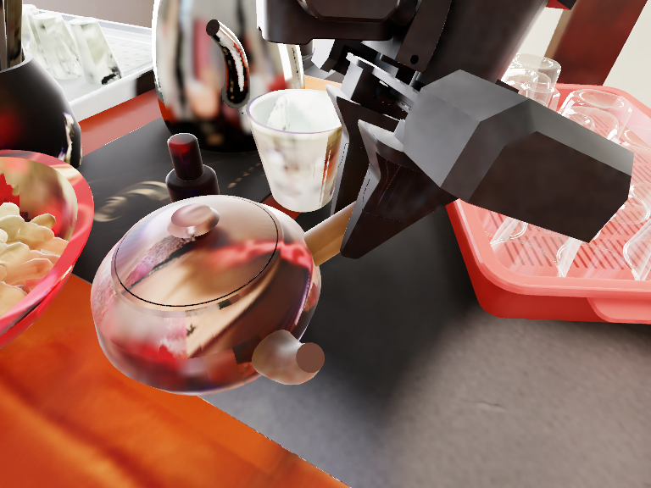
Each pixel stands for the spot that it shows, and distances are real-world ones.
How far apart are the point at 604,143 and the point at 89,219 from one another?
261 mm

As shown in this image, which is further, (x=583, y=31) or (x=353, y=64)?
(x=583, y=31)

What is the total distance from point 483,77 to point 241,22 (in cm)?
24.7

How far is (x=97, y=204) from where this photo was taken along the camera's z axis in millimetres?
319

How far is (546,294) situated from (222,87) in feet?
0.97

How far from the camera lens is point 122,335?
0.17 meters

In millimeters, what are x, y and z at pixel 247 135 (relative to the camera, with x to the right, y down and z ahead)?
(-76, -105, 369)

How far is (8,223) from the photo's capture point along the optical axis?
9.38 inches

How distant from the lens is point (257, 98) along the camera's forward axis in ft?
0.97

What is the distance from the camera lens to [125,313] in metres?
0.17

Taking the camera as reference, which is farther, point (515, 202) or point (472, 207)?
point (472, 207)

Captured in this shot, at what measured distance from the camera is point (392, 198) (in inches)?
6.98

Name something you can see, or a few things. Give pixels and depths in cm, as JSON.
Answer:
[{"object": "brown clay teapot", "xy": [247, 345], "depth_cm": 16.8}, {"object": "red tray", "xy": [574, 300], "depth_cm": 22.9}]

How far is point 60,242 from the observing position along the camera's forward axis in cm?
25.3

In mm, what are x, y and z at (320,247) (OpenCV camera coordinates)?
(-2, 2, 204)

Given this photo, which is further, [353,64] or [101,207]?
[101,207]

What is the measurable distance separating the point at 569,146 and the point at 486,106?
2.3 centimetres

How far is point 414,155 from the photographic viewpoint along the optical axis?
0.11 metres
